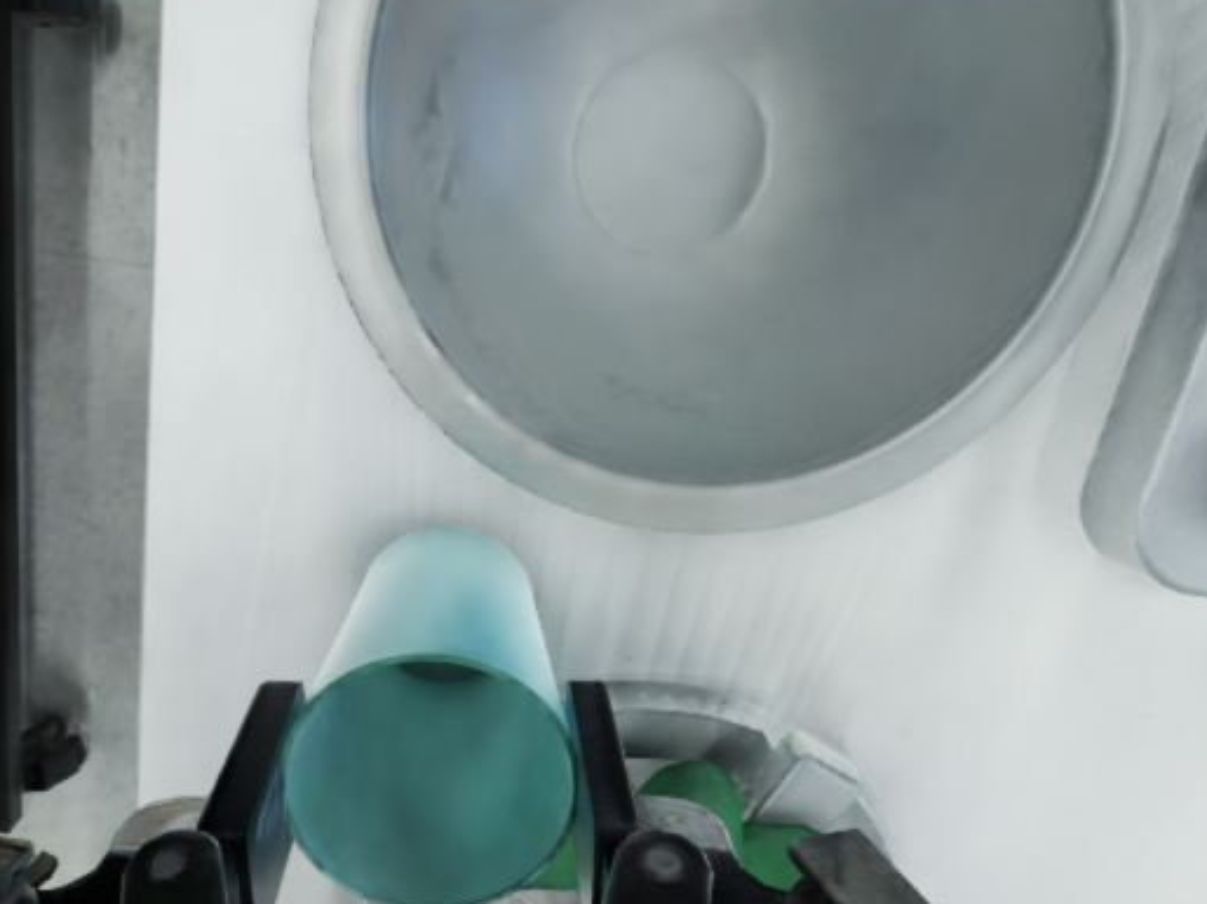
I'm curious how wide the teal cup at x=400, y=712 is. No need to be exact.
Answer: About 5 centimetres across.
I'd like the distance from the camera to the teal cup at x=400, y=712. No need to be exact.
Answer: The camera is 19 centimetres from the teal cup at x=400, y=712.
